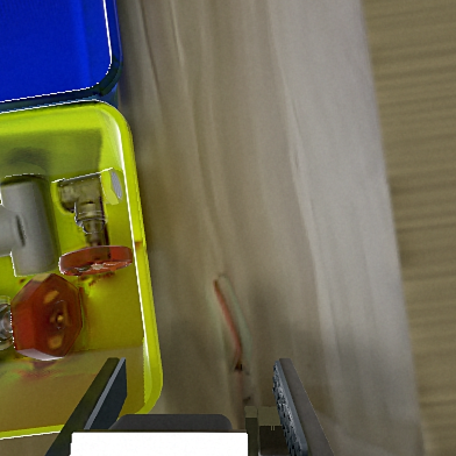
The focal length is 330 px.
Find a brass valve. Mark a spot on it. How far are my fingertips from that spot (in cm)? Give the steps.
Where the fingertips would meet: at (199, 376), depth ≈ 16.3 cm
Brass valve: at (92, 219), depth ≈ 23.5 cm
Forward = object depth - fingertip depth = 23.5 - 16.3 = 7.2 cm
Right of the fingertips ≈ -8.0 cm
Down from the fingertips ≈ -7.9 cm
Distance = sqrt(forward^2 + right^2 + down^2) = sqrt(7.2^2 + (-8.0)^2 + (-7.9)^2) = 13.4 cm
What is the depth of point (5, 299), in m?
0.24
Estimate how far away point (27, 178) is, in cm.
23.1
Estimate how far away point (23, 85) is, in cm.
27.0
